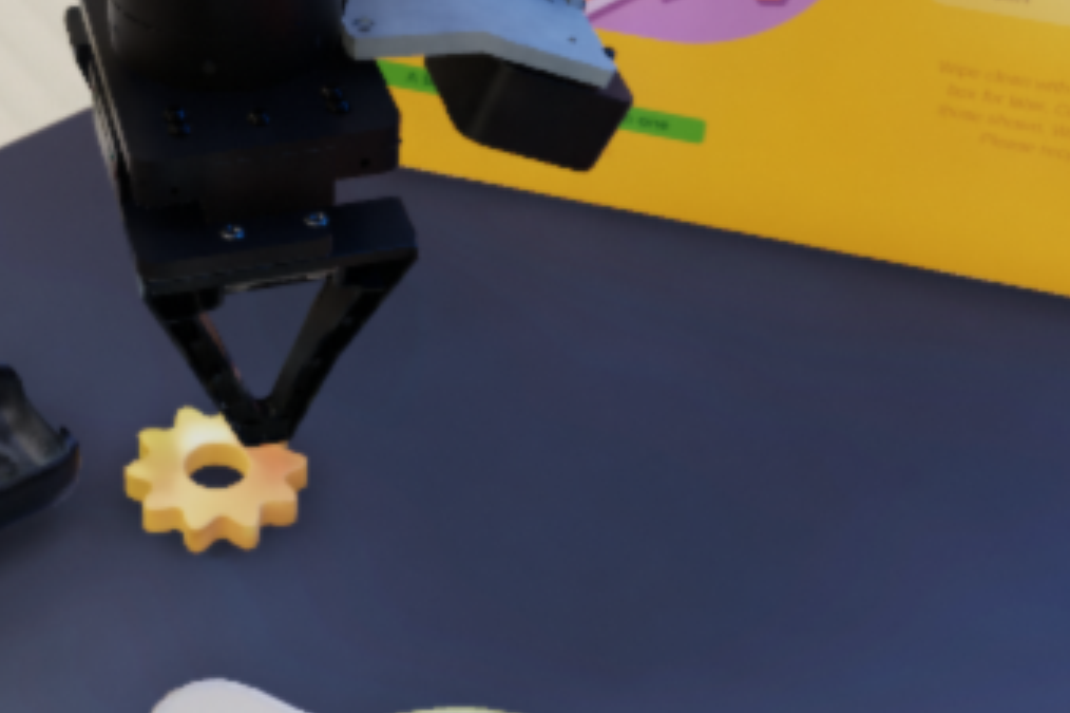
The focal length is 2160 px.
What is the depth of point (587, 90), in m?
0.534
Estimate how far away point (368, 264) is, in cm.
52.7
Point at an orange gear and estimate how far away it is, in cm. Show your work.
Pixel: (207, 524)
Opposite edges: (139, 453), (293, 519)
Apparent size = sqrt((293 - 139)**2 + (519 - 453)**2) = 168 px
Physical size ~ 5.3 cm
Distance = focal length * physical size / apparent size = 2160 * 5.3 / 168 = 68.1 cm
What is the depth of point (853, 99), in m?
0.713
